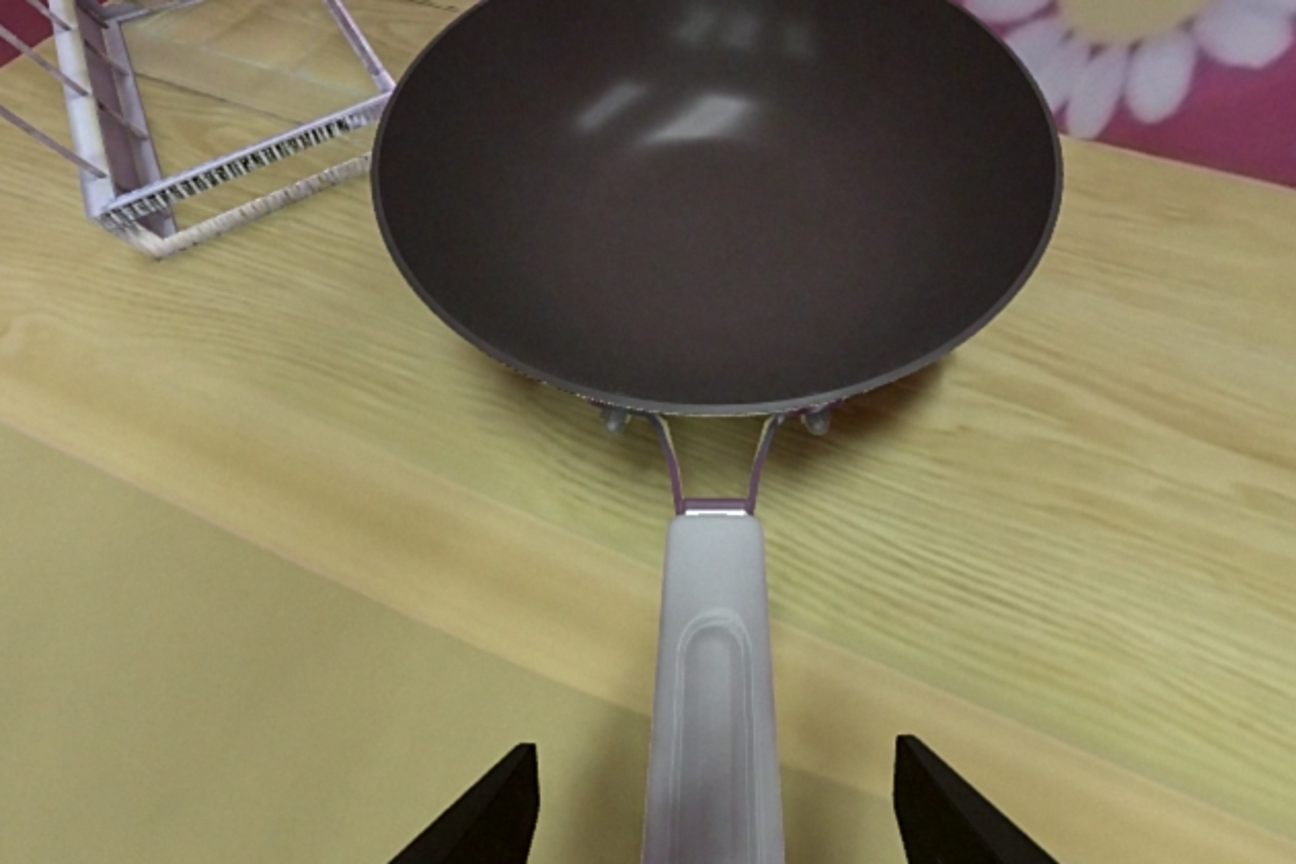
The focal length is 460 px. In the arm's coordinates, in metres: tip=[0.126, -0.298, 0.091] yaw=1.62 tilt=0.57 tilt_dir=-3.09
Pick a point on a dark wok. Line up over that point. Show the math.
Dark wok: at (886, 216)
Going straight down, the gripper lands at: (715, 726)
Error right in the image: about 0.108 m
Error up in the image: about 0.244 m
Image right, in the arm's axes = (cos(yaw), sin(yaw)) = (cos(1.62), sin(1.62)) = (-0.049, 0.999)
Image up, in the arm's axes = (-sin(yaw), cos(yaw)) = (-0.999, -0.049)
Move = error right * image right + error up * image up = 0.108 * (-0.049, 0.999) + 0.244 * (-0.999, -0.049) = (-0.249, 0.096) m
Goal = tip + move = (0.126, -0.298) + (-0.249, 0.096) = (-0.123, -0.202) m
Length of the move = sqrt((-0.249)^2 + 0.096^2) = 0.267 m
Lined up already (within 0.02 m)? 0.267 >= 0.02, so no
